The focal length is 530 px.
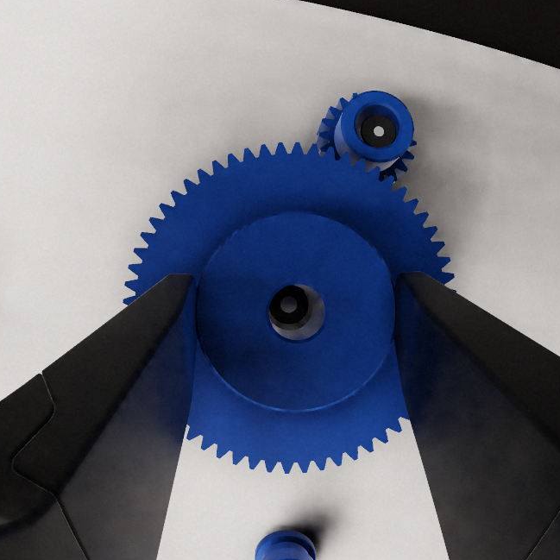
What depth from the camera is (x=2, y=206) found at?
0.119 metres

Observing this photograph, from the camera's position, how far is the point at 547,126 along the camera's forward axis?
0.125 m

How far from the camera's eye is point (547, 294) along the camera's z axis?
12.4cm

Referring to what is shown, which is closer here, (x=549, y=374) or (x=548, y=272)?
(x=549, y=374)

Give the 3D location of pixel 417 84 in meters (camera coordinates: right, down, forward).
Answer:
(0.035, -0.048, 0.123)

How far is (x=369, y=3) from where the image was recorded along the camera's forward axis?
5.10 inches

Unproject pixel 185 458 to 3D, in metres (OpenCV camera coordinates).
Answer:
(-0.022, 0.043, 0.120)

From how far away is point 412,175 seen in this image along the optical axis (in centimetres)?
12.3

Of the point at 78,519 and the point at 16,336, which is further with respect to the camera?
the point at 16,336

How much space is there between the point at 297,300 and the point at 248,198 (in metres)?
0.022

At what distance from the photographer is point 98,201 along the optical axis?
0.120 meters

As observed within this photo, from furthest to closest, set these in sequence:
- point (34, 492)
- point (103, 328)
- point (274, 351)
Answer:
point (274, 351) > point (103, 328) > point (34, 492)

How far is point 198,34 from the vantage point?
0.398ft

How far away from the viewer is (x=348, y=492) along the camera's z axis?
0.122 meters

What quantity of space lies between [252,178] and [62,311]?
0.193 ft

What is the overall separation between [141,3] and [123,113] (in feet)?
0.102

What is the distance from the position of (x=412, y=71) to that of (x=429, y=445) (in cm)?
9.3

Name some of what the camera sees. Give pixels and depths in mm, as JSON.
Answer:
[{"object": "blue disc", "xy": [345, 229], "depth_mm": 86}]
